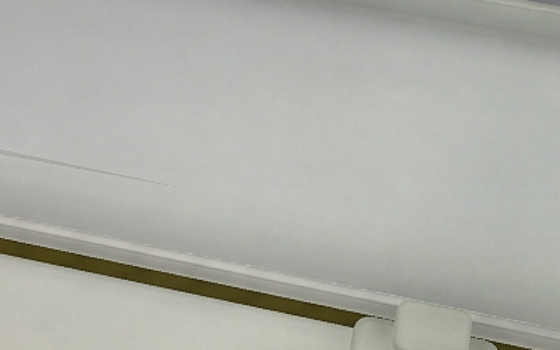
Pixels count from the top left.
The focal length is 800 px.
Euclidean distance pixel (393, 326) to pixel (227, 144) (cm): 5
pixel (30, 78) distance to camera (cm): 18
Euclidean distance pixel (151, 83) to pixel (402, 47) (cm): 6
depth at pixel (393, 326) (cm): 15
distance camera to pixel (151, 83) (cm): 18
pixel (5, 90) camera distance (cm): 18
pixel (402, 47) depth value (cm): 18
